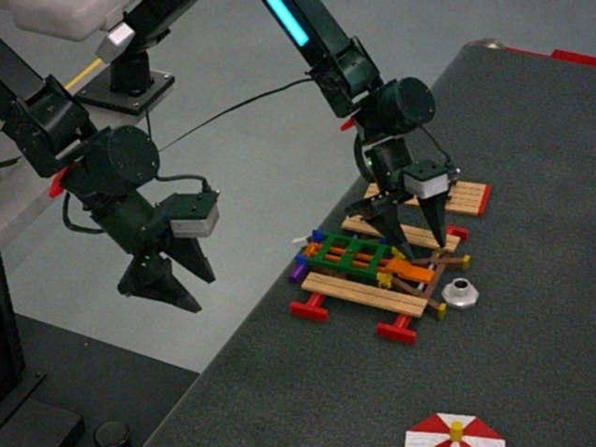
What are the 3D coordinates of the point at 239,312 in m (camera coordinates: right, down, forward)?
(-0.138, 0.211, 2.686)

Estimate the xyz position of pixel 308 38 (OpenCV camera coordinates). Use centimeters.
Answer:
(1.4, -24.0, 146.9)

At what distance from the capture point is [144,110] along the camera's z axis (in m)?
1.787

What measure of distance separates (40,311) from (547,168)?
1.421 meters

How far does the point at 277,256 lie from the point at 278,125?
2.047 feet

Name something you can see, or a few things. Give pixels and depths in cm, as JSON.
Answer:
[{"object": "red t-shaped bar", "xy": [296, 309], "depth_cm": 147.0}, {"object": "brown trestle", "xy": [440, 267], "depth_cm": 152.7}, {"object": "orange toy fork", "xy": [416, 276], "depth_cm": 150.4}, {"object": "bench", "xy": [392, 297], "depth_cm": 146.2}]

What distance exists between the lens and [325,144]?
3.263m

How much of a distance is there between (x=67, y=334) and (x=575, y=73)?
1091 mm

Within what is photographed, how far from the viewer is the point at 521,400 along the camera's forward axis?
1342 mm

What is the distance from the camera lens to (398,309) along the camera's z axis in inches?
56.82

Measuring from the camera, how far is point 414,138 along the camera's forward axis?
1.815 metres

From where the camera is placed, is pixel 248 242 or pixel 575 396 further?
pixel 248 242

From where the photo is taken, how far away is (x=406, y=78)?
1428 mm

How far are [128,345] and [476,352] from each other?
1.347 metres

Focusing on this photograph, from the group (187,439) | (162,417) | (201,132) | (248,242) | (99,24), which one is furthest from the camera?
(201,132)

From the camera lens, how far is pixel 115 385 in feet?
6.976

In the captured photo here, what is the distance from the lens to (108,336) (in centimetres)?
262.7

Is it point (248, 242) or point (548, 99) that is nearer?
point (548, 99)
